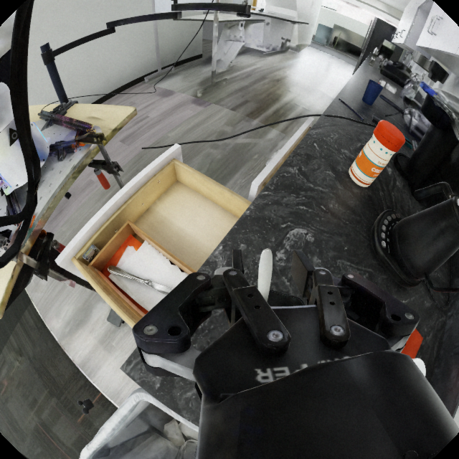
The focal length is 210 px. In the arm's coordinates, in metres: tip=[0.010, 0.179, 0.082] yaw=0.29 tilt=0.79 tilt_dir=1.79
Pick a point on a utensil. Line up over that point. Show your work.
Utensil: pixel (266, 268)
Where the gripper would land: (240, 295)
Error right in the picture ~ 0.009 m
Error up in the picture ~ 0.006 m
Picture right, in the arm's axes = (cos(yaw), sin(yaw)) = (cos(0.29), sin(0.29)) = (0.958, 0.286)
Picture up, in the arm's axes = (-sin(yaw), cos(yaw)) = (-0.286, 0.958)
Move = error right * picture right + error up * picture up = 0.009 * (0.958, 0.286) + 0.006 * (-0.286, 0.958) = (0.007, 0.008) m
New position = tip + move = (0.010, 0.179) + (0.007, 0.008) = (0.017, 0.187) m
Length of the move = sqrt(0.007**2 + 0.008**2) = 0.011 m
Lined up to begin with (within 0.02 m)? 0.011 < 0.02, so yes
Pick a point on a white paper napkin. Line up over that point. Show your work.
White paper napkin: pixel (150, 265)
Where the gripper would land: (240, 295)
Error right in the picture ~ -0.199 m
Error up in the picture ~ 0.082 m
Picture right, in the arm's axes = (cos(yaw), sin(yaw)) = (cos(0.29), sin(0.29)) = (0.958, 0.286)
Picture up, in the arm's axes = (-sin(yaw), cos(yaw)) = (-0.286, 0.958)
Move = error right * picture right + error up * picture up = -0.199 * (0.958, 0.286) + 0.082 * (-0.286, 0.958) = (-0.214, 0.022) m
New position = tip + move = (0.010, 0.179) + (-0.214, 0.022) = (-0.204, 0.201) m
Length of the move = sqrt((-0.214)**2 + 0.022**2) = 0.215 m
Lined up to begin with (within 0.02 m)? 0.215 >= 0.02, so no
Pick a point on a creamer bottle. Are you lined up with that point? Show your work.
Creamer bottle: pixel (374, 150)
Where the gripper would land: (240, 295)
Error right in the picture ~ 0.288 m
Error up in the picture ~ 0.279 m
Picture right, in the arm's axes = (cos(yaw), sin(yaw)) = (cos(0.29), sin(0.29)) = (0.958, 0.286)
Picture up, in the arm's axes = (-sin(yaw), cos(yaw)) = (-0.286, 0.958)
Move = error right * picture right + error up * picture up = 0.288 * (0.958, 0.286) + 0.279 * (-0.286, 0.958) = (0.196, 0.350) m
New position = tip + move = (0.010, 0.179) + (0.196, 0.350) = (0.206, 0.529) m
Length of the move = sqrt(0.196**2 + 0.350**2) = 0.401 m
Lined up (within 0.02 m)? 0.401 >= 0.02, so no
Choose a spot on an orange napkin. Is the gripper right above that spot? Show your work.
Orange napkin: pixel (112, 262)
Where the gripper would land: (240, 295)
Error right in the picture ~ -0.300 m
Error up in the picture ~ 0.078 m
Picture right, in the arm's axes = (cos(yaw), sin(yaw)) = (cos(0.29), sin(0.29)) = (0.958, 0.286)
Picture up, in the arm's axes = (-sin(yaw), cos(yaw)) = (-0.286, 0.958)
Move = error right * picture right + error up * picture up = -0.300 * (0.958, 0.286) + 0.078 * (-0.286, 0.958) = (-0.310, -0.011) m
New position = tip + move = (0.010, 0.179) + (-0.310, -0.011) = (-0.300, 0.168) m
Length of the move = sqrt((-0.310)**2 + (-0.011)**2) = 0.310 m
Lined up (within 0.02 m)? 0.310 >= 0.02, so no
